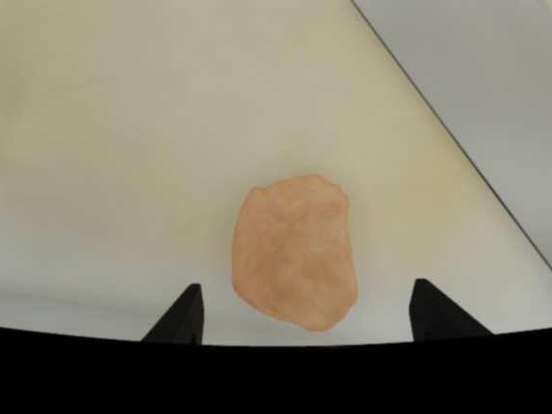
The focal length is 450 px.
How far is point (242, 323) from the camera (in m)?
0.162
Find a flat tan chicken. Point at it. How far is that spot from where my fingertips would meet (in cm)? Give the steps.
Where the fingertips would meet: at (306, 296), depth ≈ 13.9 cm
Flat tan chicken: at (318, 271), depth ≈ 14.6 cm
Forward = object depth − fingertip depth = 14.6 − 13.9 = 0.7 cm
Right of the fingertips ≈ 0.4 cm
Down from the fingertips ≈ -0.7 cm
Distance = √(forward² + right² + down²) = √(0.7² + 0.4² + (-0.7)²) = 1.1 cm
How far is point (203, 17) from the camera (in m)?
0.152
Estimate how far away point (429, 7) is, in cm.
14.8
